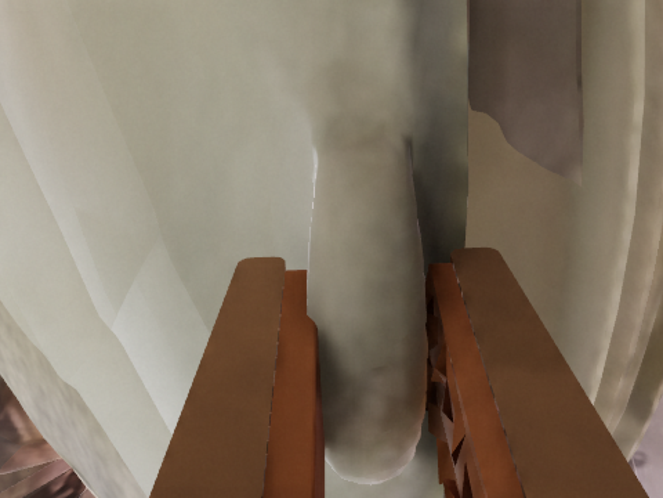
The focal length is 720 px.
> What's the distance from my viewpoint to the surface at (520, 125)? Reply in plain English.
8.9cm or so.
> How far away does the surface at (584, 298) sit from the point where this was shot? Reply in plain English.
It's roughly 9.2cm from the lens.
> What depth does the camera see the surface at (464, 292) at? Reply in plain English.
I'd say 5.9cm.
